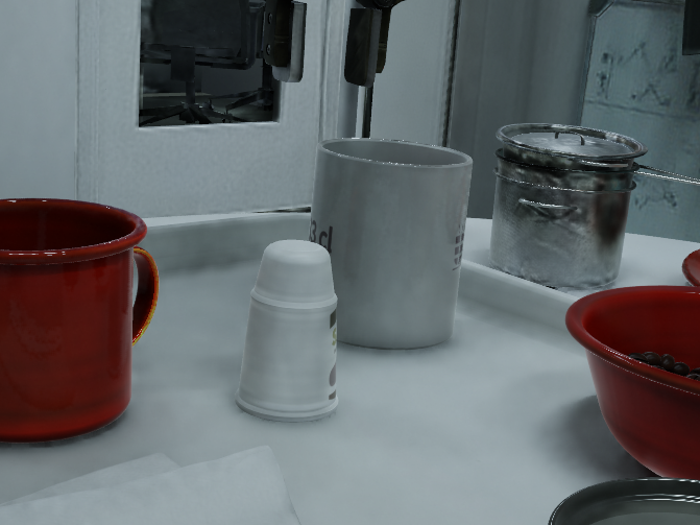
Query: Taking the white container at x=271, y=380 as the closer one, how much farther is the silver canister at x=523, y=238?
Result: roughly 26.2 cm
Query: From the camera's point of view, is point x=450, y=14 or the white mug at x=390, y=254 farther away?
Result: point x=450, y=14
Query: is point x=386, y=186 more distant from the lens than point x=153, y=437
Result: yes
Query: Need the closer of point x=373, y=121 and the red mug at x=48, y=302 to the camera.
Result: the red mug at x=48, y=302
Query: Quick one: depth of point x=276, y=492?
Result: roughly 36.8 cm
Query: i need the depth for point x=260, y=440
Result: roughly 47.4 cm
Query: Tell me how far into the scene point x=310, y=421 sits, measured from the camera.
Result: roughly 49.7 cm
Query: How far does the white mug at x=390, y=254 sit from the silver canister at x=523, y=238?
Result: roughly 19.6 cm
